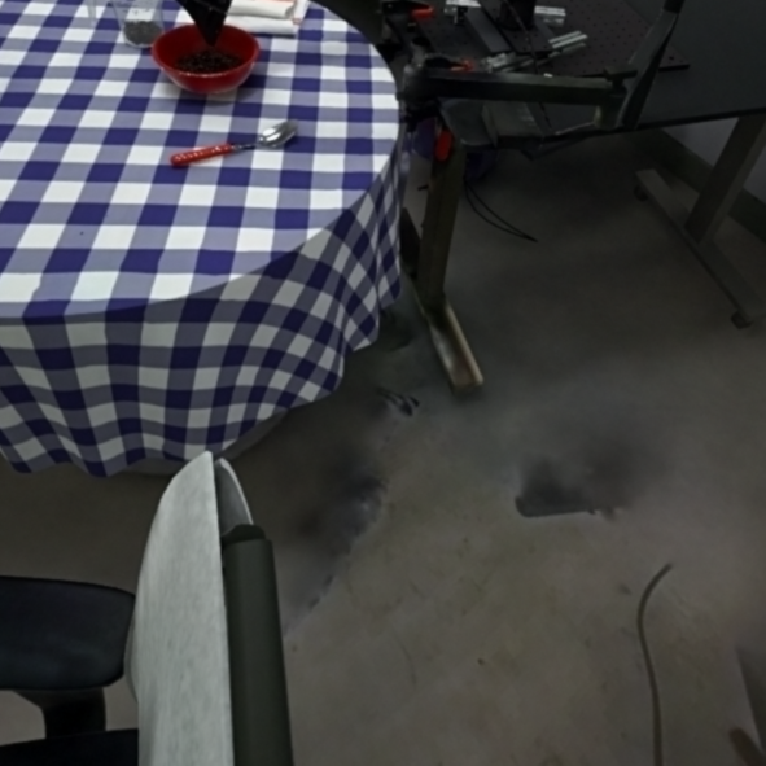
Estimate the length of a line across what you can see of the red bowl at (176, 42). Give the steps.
Physical size: about 15.0 cm
Edges: (153, 57), (253, 61)
Apparent size = sqrt((253 - 153)^2 + (61 - 57)^2) = 100 px
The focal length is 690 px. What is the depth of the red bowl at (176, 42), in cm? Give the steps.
Depth = focal length * physical size / apparent size = 690 * 15.0 / 100 = 103.5 cm
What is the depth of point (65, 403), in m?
0.89
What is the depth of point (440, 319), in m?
1.67
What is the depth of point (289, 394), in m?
1.10
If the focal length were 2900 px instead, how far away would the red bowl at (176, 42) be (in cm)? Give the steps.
Depth = focal length * physical size / apparent size = 2900 * 15.0 / 100 = 435.0 cm
